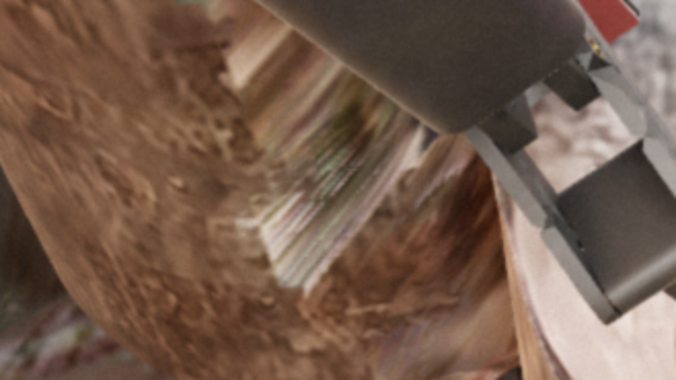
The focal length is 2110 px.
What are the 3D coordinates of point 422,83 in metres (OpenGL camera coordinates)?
(0.017, 0.021, -0.417)

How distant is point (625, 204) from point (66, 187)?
0.561m

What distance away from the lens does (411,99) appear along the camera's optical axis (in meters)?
0.421

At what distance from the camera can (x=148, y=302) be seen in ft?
3.445

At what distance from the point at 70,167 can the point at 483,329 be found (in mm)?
238

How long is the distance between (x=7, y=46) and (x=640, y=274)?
1.611ft

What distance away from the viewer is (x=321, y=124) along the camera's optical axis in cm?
88.8

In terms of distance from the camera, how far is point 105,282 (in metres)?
1.062

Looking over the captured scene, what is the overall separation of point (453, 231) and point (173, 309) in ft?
0.500

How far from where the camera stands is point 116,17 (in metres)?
0.829

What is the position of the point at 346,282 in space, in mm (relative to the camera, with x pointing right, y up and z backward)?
(4, -44, -999)

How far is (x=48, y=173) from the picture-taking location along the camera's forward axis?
985 millimetres

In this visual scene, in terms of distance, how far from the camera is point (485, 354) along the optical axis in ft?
3.558

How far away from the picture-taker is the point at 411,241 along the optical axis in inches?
38.57

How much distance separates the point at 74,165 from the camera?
954 millimetres

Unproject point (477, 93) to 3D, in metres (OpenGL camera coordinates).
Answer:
(0.028, 0.020, -0.426)
